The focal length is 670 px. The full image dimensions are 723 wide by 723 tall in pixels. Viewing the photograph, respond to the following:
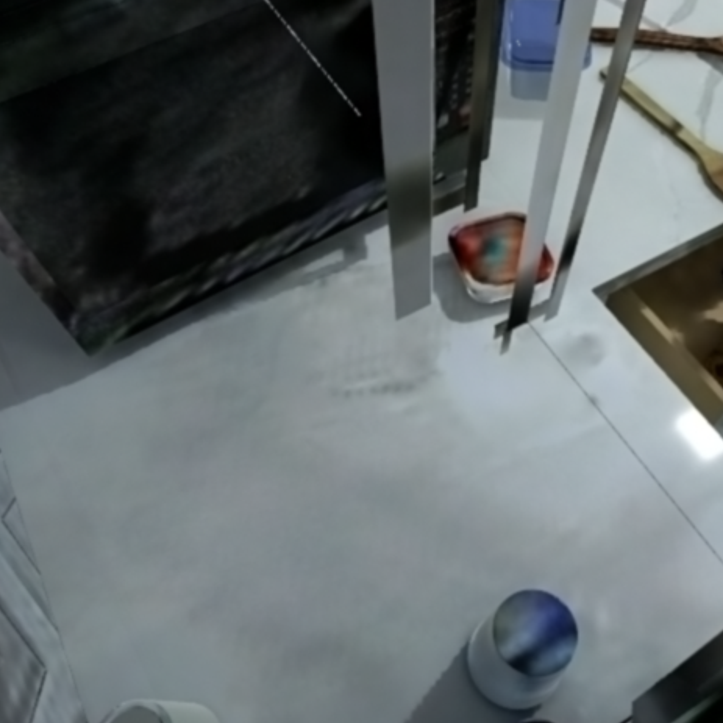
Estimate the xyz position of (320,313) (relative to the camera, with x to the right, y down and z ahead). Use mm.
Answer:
(-44, -52, 768)

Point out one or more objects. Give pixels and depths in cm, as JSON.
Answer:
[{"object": "cylindrical container", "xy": [502, 666], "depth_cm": 43.7}]

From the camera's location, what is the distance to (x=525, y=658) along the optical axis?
0.424 meters

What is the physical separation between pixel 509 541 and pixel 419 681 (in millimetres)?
151

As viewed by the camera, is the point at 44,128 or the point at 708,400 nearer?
the point at 44,128

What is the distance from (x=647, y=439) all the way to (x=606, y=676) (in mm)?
237

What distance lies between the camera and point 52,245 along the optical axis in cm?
61.2

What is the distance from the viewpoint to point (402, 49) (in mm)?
195

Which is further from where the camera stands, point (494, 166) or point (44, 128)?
point (494, 166)

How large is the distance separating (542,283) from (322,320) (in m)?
0.256

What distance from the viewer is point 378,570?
1.970 feet

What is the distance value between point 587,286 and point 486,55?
0.569m

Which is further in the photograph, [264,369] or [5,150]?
[264,369]

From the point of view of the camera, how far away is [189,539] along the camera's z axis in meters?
0.635

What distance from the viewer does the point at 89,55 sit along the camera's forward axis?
52.2 centimetres

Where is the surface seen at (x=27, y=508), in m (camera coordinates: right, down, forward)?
(-0.326, 0.146, 0.669)

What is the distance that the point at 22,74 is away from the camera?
508mm

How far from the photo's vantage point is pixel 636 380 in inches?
26.95
